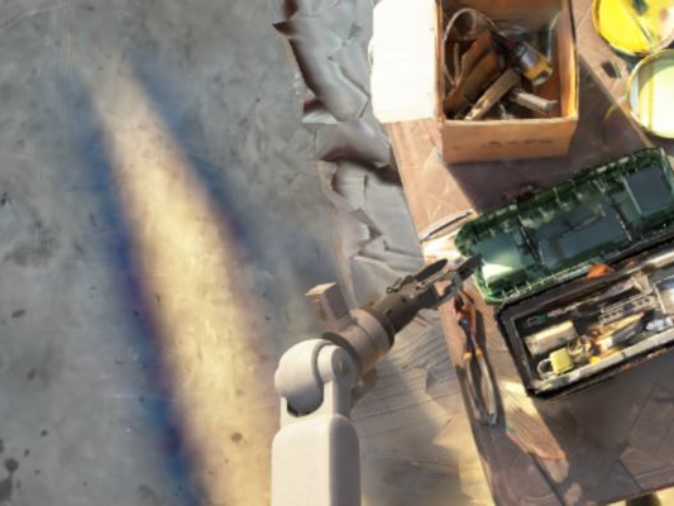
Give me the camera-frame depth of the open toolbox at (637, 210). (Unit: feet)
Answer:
6.5 feet
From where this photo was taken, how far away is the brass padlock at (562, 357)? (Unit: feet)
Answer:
6.4 feet
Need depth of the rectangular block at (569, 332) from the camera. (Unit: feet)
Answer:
6.4 feet
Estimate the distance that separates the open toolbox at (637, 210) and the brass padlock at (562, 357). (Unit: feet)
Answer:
0.8 feet
